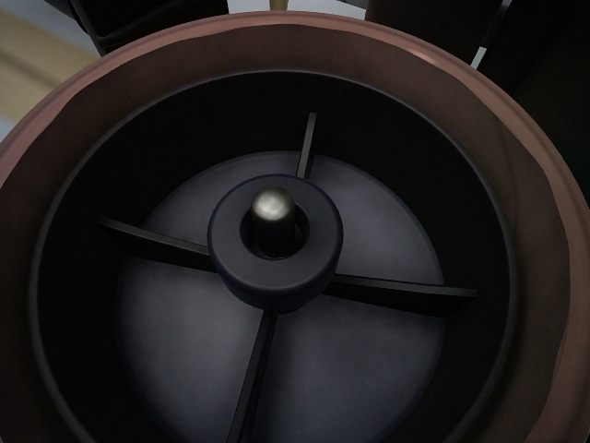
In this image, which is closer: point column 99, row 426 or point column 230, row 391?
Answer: point column 99, row 426
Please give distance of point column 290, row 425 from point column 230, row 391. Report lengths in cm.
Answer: about 1.2 centimetres
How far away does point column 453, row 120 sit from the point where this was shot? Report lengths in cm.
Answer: about 6.6 centimetres
